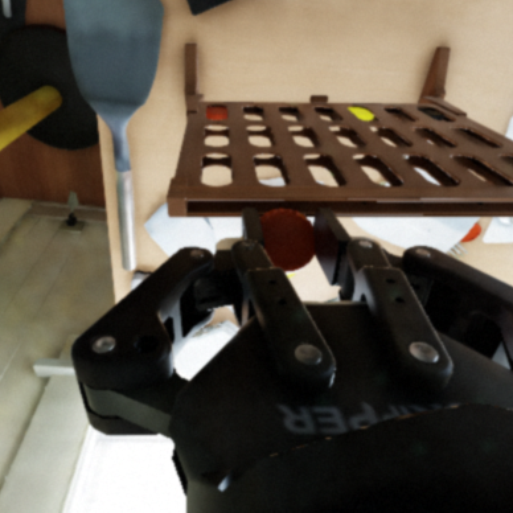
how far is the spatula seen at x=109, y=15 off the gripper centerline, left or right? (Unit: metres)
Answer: Left 0.136 metres
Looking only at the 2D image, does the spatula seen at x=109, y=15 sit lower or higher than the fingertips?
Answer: Higher
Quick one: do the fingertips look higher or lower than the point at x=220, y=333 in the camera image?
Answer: Higher
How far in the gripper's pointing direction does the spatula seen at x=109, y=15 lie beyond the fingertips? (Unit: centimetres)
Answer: 24.3 centimetres
